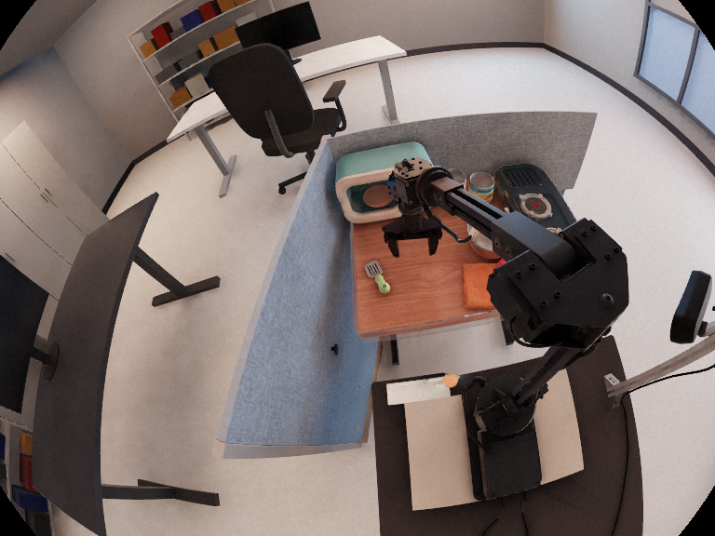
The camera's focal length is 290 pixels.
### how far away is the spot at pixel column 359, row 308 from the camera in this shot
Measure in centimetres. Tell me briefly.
The spot at pixel column 359, row 308 sits about 60.5cm away.

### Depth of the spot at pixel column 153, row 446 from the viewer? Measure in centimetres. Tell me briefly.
The depth is 117.6cm.

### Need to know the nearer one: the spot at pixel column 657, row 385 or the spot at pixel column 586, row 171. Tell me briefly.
The spot at pixel column 657, row 385 is nearer.

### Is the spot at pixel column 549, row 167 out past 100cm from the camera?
Nope.

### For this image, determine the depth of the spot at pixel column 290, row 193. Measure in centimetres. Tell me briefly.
Depth: 204.7cm.

